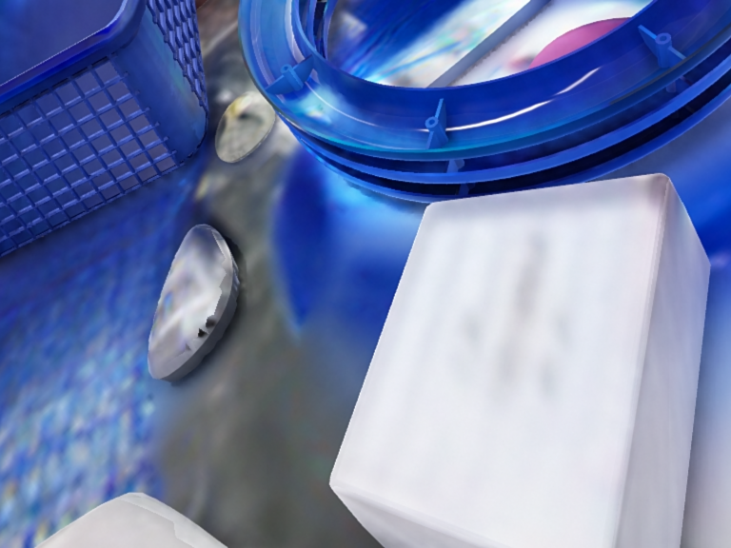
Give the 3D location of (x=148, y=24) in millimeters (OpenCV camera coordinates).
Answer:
(-112, -129, 387)

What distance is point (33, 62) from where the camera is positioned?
0.535m

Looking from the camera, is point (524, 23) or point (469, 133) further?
point (524, 23)

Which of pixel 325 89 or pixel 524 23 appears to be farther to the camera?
pixel 524 23

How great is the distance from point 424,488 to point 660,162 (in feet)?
0.696

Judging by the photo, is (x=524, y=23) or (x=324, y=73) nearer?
(x=324, y=73)

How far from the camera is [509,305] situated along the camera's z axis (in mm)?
243

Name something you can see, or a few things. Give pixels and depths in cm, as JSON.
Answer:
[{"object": "flat blue ring", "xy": [534, 114], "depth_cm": 32.5}, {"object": "silvery grey oval disc", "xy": [201, 322], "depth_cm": 38.7}, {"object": "blue plastic basket", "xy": [141, 112], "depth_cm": 42.2}, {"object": "white box", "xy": [516, 300], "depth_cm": 24.3}]

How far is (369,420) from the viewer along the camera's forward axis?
9.59 inches

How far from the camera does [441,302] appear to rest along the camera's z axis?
0.255m

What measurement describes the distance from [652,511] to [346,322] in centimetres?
18.5

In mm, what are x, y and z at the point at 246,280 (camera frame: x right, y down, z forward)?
(-66, 3, 416)

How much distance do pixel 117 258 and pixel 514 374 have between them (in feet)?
1.024

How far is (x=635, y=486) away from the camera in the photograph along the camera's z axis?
212mm

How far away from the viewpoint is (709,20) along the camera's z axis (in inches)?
12.23

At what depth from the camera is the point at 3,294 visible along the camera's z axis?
0.493m

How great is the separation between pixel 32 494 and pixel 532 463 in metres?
0.298

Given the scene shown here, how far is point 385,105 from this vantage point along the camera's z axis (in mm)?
359
